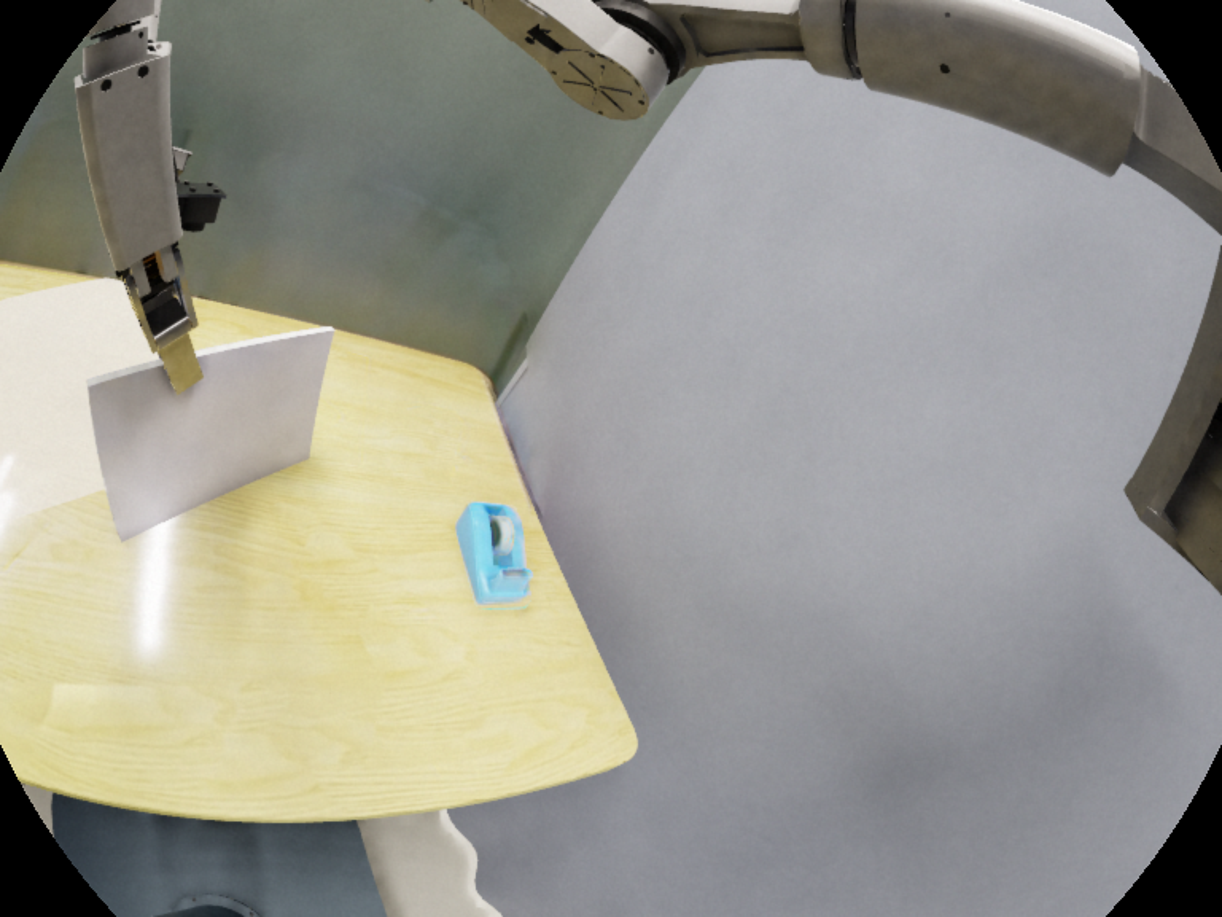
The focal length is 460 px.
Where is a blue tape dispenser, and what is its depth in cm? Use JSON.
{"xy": [508, 585], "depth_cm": 39.7}
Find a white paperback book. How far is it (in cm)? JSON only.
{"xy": [220, 433], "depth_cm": 27.3}
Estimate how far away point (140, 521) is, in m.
0.225
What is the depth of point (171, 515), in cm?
25.5
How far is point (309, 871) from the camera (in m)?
0.376
